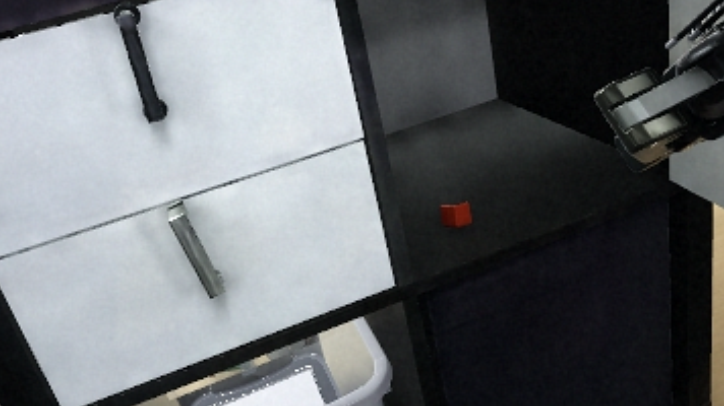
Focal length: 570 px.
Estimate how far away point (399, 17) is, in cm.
90.1
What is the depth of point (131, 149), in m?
0.466
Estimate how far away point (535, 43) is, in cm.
83.8
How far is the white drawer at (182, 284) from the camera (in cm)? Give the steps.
Real size ≈ 32.8 cm
Edges: (24, 336), (379, 220)
Size in pixels = sqrt((379 - 24)^2 + (336 - 220)^2) = 373 px
Distance = focal length * real size / size in pixels = 570 * 32.8 / 373 = 50.1 cm
